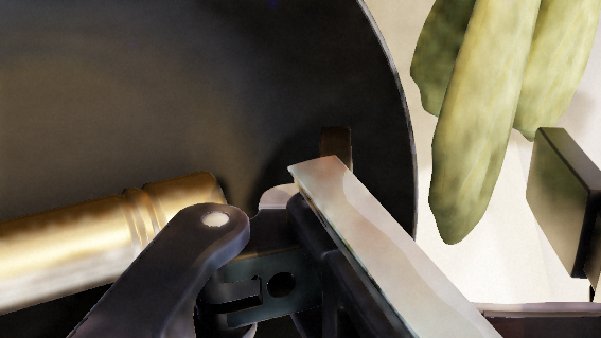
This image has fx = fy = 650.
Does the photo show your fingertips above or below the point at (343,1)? In the photo, the fingertips are below the point at (343,1).
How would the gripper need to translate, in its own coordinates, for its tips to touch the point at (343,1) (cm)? The fingertips need to go 2.4 centimeters to the left, 3.8 centimeters up and 1.4 centimeters forward.
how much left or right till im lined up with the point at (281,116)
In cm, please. 4.3 centimeters to the left or so.
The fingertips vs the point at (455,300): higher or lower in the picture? In the picture, the fingertips appear higher than the point at (455,300).
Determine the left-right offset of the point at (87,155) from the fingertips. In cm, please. Estimate: 10.1 centimeters to the left.
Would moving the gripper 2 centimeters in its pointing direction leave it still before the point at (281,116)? yes
